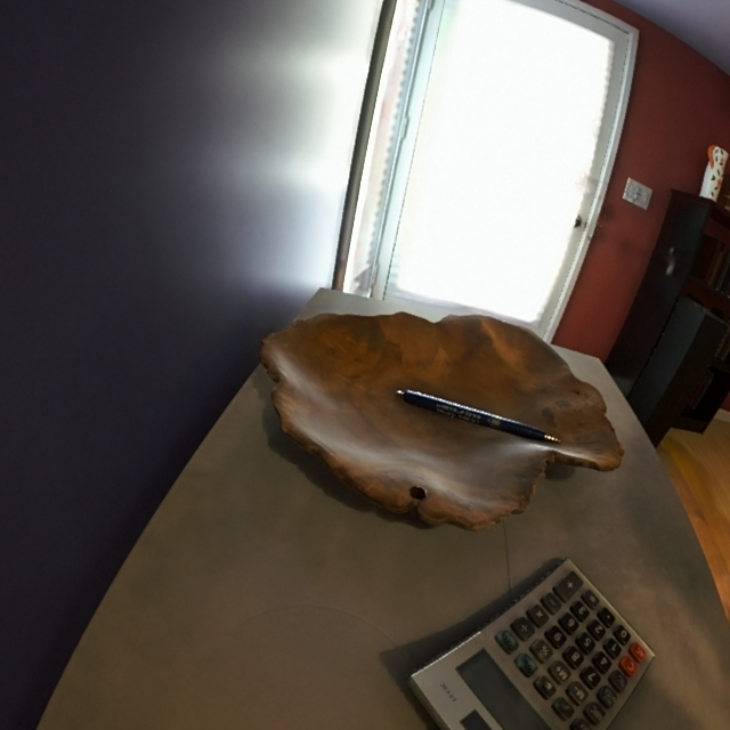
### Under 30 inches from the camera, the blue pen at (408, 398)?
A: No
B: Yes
B

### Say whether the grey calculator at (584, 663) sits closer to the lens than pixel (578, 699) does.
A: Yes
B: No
B

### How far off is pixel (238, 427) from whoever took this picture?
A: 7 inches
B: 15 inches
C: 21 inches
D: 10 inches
D

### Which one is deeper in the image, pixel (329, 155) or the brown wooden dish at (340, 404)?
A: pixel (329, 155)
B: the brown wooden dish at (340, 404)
A

